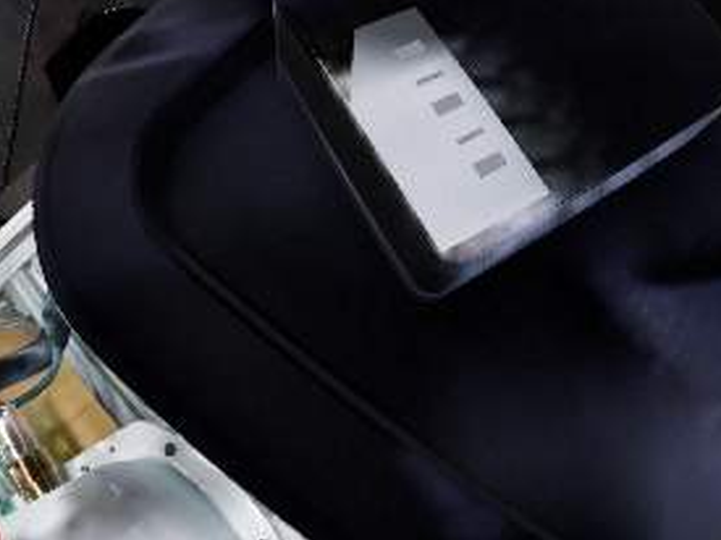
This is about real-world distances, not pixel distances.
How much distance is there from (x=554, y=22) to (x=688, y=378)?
14.8 centimetres

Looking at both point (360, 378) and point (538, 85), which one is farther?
point (360, 378)

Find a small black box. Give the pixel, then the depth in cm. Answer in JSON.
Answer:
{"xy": [436, 142], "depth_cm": 17.5}

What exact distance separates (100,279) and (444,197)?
4.50 inches

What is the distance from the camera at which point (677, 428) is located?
0.696 ft

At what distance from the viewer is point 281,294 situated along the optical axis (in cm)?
21.5

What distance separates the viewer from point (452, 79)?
0.595 ft

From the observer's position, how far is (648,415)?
0.698 ft

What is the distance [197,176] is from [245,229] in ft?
0.093

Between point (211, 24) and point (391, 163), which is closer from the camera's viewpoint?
point (391, 163)

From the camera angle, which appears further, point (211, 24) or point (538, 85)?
point (211, 24)

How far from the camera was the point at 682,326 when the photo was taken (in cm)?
22.3

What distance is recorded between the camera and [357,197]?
21.3 cm

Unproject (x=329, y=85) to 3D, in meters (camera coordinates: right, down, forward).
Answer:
(-0.010, -0.056, 0.179)

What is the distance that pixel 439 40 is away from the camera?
185 millimetres

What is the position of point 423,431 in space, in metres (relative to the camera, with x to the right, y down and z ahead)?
(0.022, 0.056, 0.207)

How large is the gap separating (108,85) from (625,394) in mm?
228

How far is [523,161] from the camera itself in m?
0.176
